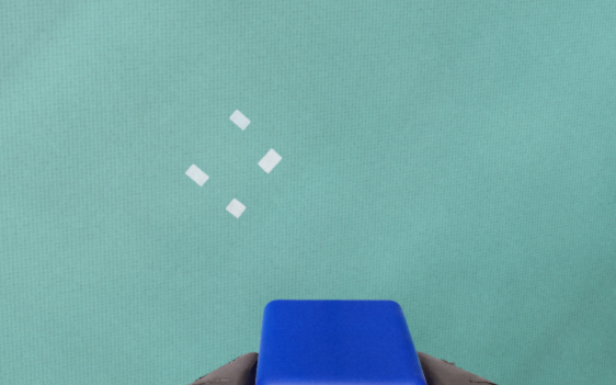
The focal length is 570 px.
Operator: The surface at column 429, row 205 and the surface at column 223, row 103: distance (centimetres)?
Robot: 10.1 centimetres
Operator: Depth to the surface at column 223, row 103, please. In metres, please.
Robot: 0.230 metres
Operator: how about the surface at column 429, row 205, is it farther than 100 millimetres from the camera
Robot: yes
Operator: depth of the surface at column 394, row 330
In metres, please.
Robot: 0.151 metres
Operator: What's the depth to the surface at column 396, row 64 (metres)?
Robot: 0.245 metres
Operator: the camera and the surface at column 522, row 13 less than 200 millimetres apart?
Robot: no
